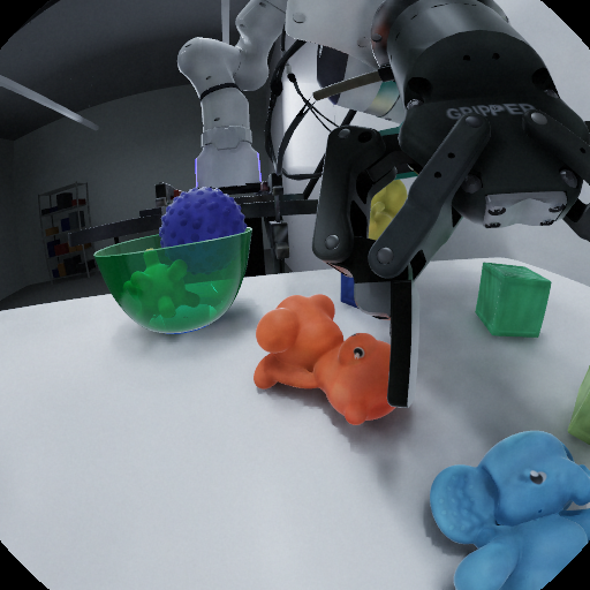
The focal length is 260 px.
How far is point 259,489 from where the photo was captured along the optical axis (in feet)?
0.286

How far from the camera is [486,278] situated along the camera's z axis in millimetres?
204

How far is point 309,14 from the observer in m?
0.079

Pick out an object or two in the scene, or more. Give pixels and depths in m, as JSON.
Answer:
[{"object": "green cube", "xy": [514, 299], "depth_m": 0.168}, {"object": "orange toy", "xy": [363, 382], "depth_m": 0.110}, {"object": "green bowl", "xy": [198, 282], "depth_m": 0.182}]

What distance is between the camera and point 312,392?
0.147m

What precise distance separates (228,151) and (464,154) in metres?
0.541

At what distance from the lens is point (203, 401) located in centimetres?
14.0

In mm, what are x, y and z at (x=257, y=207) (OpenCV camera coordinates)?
(-61, -142, 414)

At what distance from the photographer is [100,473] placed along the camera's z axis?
81mm

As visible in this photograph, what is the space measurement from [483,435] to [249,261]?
0.510 m

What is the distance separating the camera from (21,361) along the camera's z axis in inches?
6.14

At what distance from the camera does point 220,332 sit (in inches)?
8.80

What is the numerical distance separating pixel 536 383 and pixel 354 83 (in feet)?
0.723

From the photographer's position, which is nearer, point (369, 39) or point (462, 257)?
point (369, 39)

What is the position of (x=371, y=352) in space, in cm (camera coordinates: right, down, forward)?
(3.6, 2.7, 12.0)

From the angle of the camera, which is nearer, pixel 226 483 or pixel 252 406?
pixel 226 483

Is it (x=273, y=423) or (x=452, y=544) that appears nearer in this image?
(x=452, y=544)

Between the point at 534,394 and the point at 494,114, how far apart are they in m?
0.160
